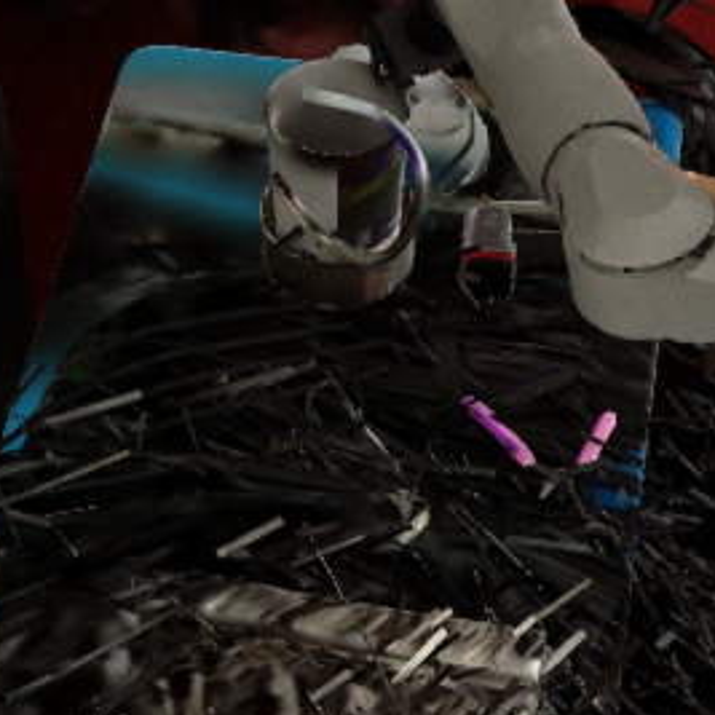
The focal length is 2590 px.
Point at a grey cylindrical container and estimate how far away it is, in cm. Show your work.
Pixel: (333, 108)
Endpoints: (270, 162), (425, 162)
Apparent span = 425 - 270 = 155 px
True span ≈ 14.8 cm
Depth = focal length · true span / apparent span = 2590 · 14.8 / 155 = 247.3 cm
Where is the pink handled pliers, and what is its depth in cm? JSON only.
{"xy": [483, 413], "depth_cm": 241.2}
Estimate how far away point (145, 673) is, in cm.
200.2
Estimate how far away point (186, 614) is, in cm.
213.9
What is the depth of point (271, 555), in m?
2.232
